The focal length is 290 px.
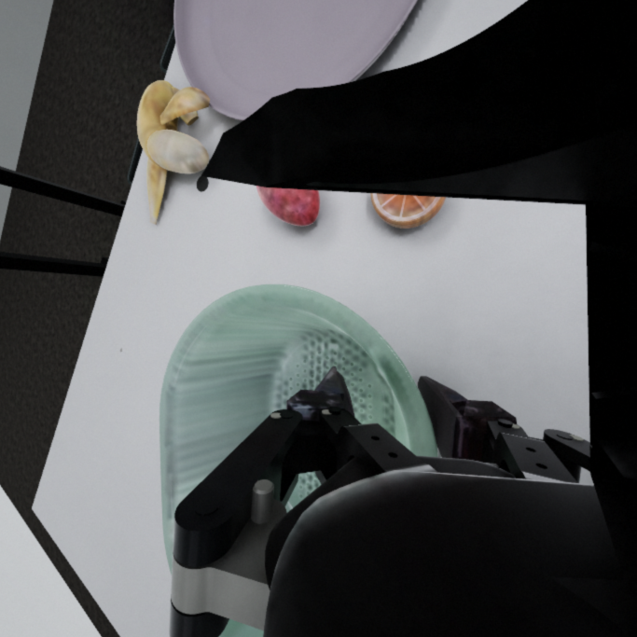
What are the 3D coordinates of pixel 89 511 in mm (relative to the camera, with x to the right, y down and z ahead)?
(-324, 271, 422)

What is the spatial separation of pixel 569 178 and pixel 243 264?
29.8 cm

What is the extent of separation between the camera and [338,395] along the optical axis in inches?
4.99

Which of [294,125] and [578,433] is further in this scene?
[578,433]

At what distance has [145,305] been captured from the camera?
0.36 m

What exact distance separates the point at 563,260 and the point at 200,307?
0.33 metres

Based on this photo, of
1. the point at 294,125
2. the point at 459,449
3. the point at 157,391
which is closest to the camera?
the point at 294,125

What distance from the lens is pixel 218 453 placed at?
237 mm

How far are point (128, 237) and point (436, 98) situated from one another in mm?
437

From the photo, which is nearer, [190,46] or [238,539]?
[238,539]

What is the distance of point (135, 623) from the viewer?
15.37 inches

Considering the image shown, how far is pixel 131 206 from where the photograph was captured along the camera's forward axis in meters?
0.36

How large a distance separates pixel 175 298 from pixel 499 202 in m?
0.33

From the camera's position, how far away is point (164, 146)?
0.28 m

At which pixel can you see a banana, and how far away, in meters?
[164,124], 0.296 meters

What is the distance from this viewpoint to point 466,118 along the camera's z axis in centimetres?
1.5

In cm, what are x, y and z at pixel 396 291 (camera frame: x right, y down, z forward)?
(6.5, -2.3, 23.4)

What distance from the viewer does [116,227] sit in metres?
1.51
